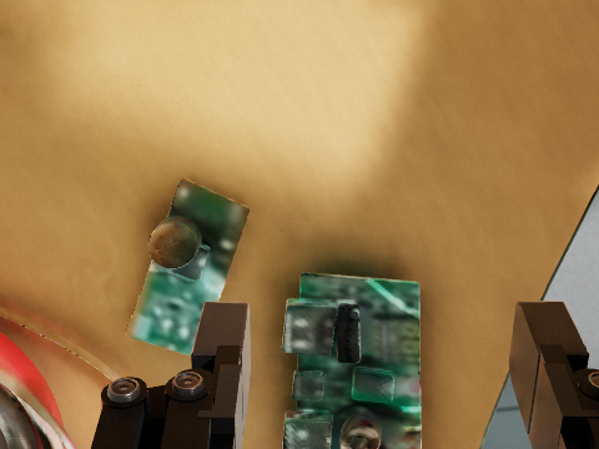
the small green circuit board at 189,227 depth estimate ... 244mm
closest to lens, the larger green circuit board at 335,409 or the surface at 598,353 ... the larger green circuit board at 335,409
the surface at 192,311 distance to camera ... 257mm
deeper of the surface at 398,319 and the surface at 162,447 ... the surface at 398,319
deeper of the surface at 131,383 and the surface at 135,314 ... the surface at 135,314
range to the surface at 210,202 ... 248mm
